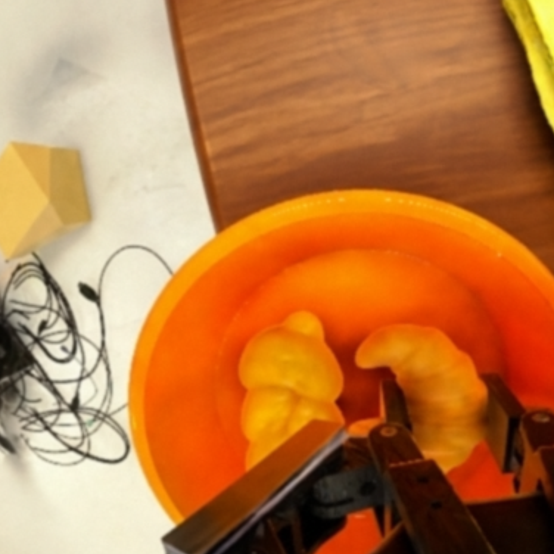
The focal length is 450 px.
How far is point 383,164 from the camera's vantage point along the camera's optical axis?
0.528ft

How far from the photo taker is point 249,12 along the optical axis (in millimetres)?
160

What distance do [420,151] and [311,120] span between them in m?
0.042

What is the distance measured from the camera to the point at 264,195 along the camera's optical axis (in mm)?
170

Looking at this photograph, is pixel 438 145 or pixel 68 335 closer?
pixel 438 145

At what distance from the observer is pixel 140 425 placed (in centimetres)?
14.7

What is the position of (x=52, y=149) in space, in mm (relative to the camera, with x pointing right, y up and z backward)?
(-502, 275, -893)

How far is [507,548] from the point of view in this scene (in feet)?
0.217

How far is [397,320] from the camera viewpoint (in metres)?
0.167

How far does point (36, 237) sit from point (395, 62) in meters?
0.923

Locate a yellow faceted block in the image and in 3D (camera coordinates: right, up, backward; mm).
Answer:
(21,223), at (-546, 112, -858)

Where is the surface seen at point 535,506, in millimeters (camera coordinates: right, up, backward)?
(53, -49, -76)

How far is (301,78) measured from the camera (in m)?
0.161

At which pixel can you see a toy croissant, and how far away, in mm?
(432, 397), 137 mm

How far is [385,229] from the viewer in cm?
14.6

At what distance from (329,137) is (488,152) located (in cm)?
6.1

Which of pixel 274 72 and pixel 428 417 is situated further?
pixel 274 72

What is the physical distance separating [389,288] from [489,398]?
0.182ft

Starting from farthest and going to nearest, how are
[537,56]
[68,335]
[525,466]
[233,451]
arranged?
1. [68,335]
2. [233,451]
3. [537,56]
4. [525,466]
